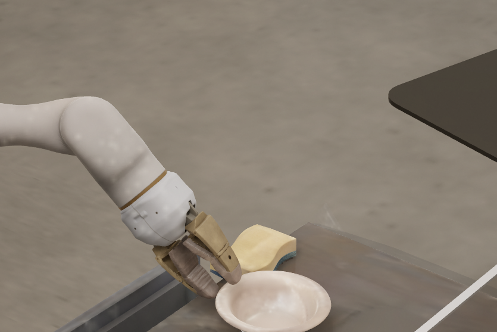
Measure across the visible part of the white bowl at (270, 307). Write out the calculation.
Real size ≈ 14.9 cm
Opposite edges: (216, 307), (330, 307)
Apparent size = 330 - 216 = 114 px
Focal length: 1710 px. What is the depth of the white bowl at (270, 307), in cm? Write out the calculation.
Distance = focal length * real size / apparent size = 1710 * 14.9 / 114 = 223.5 cm
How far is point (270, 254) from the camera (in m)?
2.370
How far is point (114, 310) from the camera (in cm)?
253.2
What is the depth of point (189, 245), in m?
2.224
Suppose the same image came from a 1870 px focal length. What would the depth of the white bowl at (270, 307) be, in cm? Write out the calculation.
Distance = focal length * real size / apparent size = 1870 * 14.9 / 114 = 244.4 cm
